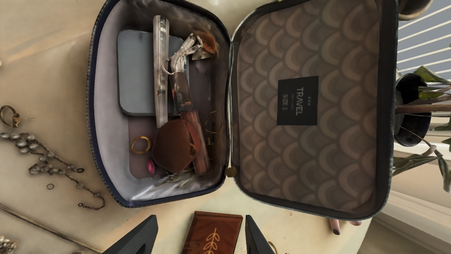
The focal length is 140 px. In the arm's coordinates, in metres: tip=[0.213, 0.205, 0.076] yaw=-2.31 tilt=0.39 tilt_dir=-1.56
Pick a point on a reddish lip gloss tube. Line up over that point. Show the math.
Reddish lip gloss tube: pixel (203, 160)
Going straight down, the gripper lands at: (192, 175)
Offset right in the image ≈ 0.012 m
Offset up in the image ≈ 0.023 m
Image right, in the arm's axes = (cos(yaw), sin(yaw)) = (cos(-2.31), sin(-2.31)) = (-0.674, -0.739)
Image up, in the arm's axes = (-sin(yaw), cos(yaw)) = (0.739, -0.674)
Move = offset right · image right + offset up · image up = 0.012 · (-0.674, -0.739) + 0.023 · (0.739, -0.674) = (0.009, -0.024) m
New position = tip + move = (0.213, 0.205) + (0.009, -0.024) = (0.222, 0.181) m
Distance to move = √(0.009² + (-0.024)²) = 0.026 m
Lined up before moving (within 0.02 m)? 0.026 ≥ 0.02, so no
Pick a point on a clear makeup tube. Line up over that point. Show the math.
Clear makeup tube: pixel (160, 30)
Going straight down, the gripper lands at: (192, 175)
Offset right in the image ≈ -0.034 m
Offset up in the image ≈ 0.162 m
Image right, in the arm's axes = (cos(yaw), sin(yaw)) = (cos(-2.31), sin(-2.31)) = (-0.674, -0.739)
Image up, in the arm's axes = (-sin(yaw), cos(yaw)) = (0.739, -0.674)
Move = offset right · image right + offset up · image up = -0.034 · (-0.674, -0.739) + 0.162 · (0.739, -0.674) = (0.143, -0.084) m
New position = tip + move = (0.213, 0.205) + (0.143, -0.084) = (0.356, 0.121) m
Distance to move = √(0.143² + (-0.084)²) = 0.166 m
Lined up before moving (within 0.02 m)? 0.166 ≥ 0.02, so no
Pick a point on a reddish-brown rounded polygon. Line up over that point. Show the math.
Reddish-brown rounded polygon: pixel (176, 152)
Going straight down, the gripper lands at: (192, 175)
Offset right in the image ≈ -0.018 m
Offset up in the image ≈ 0.036 m
Image right, in the arm's axes = (cos(yaw), sin(yaw)) = (cos(-2.31), sin(-2.31)) = (-0.674, -0.739)
Image up, in the arm's axes = (-sin(yaw), cos(yaw)) = (0.739, -0.674)
Move = offset right · image right + offset up · image up = -0.018 · (-0.674, -0.739) + 0.036 · (0.739, -0.674) = (0.039, -0.011) m
New position = tip + move = (0.213, 0.205) + (0.039, -0.011) = (0.252, 0.194) m
Distance to move = √(0.039² + (-0.011)²) = 0.041 m
Lined up before moving (within 0.02 m)? 0.041 ≥ 0.02, so no
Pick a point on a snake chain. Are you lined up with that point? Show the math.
Snake chain: pixel (86, 246)
Going straight down, the gripper lands at: (192, 175)
Offset right in the image ≈ -0.113 m
Offset up in the image ≈ -0.068 m
Image right, in the arm's axes = (cos(yaw), sin(yaw)) = (cos(-2.31), sin(-2.31)) = (-0.674, -0.739)
Image up, in the arm's axes = (-sin(yaw), cos(yaw)) = (0.739, -0.674)
Move = offset right · image right + offset up · image up = -0.113 · (-0.674, -0.739) + (-0.068) · (0.739, -0.674) = (0.026, 0.129) m
New position = tip + move = (0.213, 0.205) + (0.026, 0.129) = (0.239, 0.334) m
Distance to move = √(0.026² + 0.129²) = 0.132 m
Lined up (within 0.02 m)? 0.132 ≥ 0.02, so no
